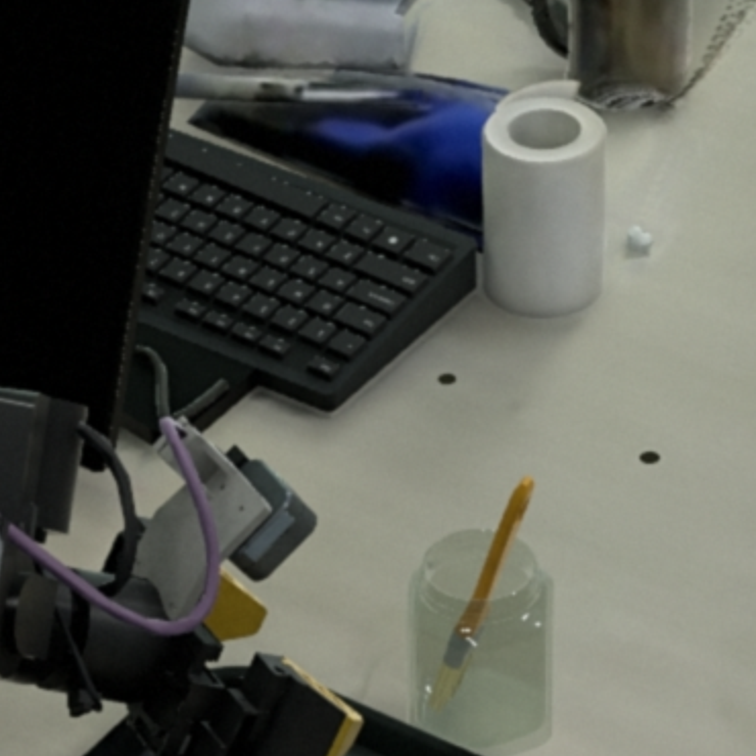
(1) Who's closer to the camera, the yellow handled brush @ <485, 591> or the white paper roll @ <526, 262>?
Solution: yellow handled brush
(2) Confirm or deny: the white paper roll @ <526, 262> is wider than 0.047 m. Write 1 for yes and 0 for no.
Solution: 1
